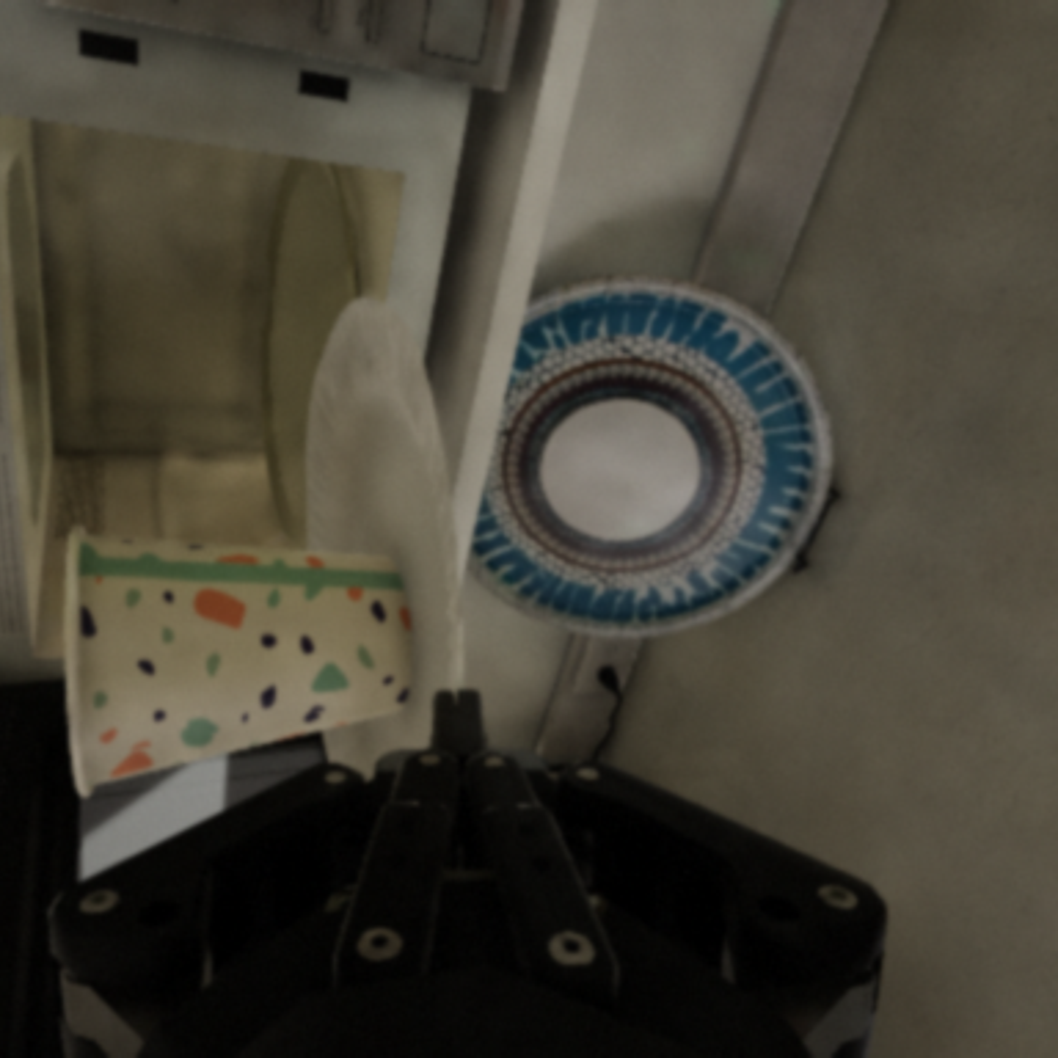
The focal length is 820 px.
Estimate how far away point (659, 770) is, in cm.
115.6
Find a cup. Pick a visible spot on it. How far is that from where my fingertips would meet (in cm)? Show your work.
Where the fingertips would meet: pixel (455, 727), depth ~ 20.9 cm
Cup: pixel (141, 607), depth ~ 25.2 cm
Ahead = object depth - fingertip depth = 25.2 - 20.9 = 4.3 cm
Right of the fingertips ~ -9.6 cm
Down from the fingertips ~ -2.6 cm
Total distance = sqrt(ahead**2 + right**2 + down**2) = sqrt(4.3**2 + (-9.6)**2 + (-2.6)**2) = 10.8 cm
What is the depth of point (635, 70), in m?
0.769
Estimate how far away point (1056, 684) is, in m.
0.665
